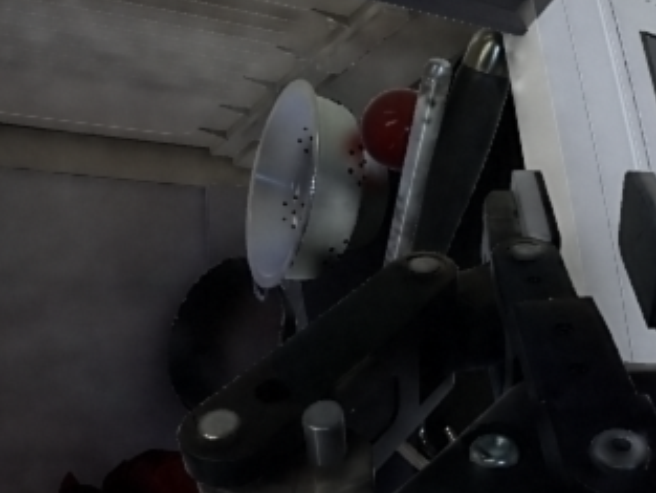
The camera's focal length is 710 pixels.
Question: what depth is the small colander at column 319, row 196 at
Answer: Roughly 12.0 inches.

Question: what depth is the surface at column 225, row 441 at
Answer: Roughly 3.4 inches.

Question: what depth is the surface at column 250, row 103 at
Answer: Roughly 15.4 inches.

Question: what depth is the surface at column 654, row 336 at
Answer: Roughly 8.4 inches.

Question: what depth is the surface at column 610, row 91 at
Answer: Roughly 9.2 inches.

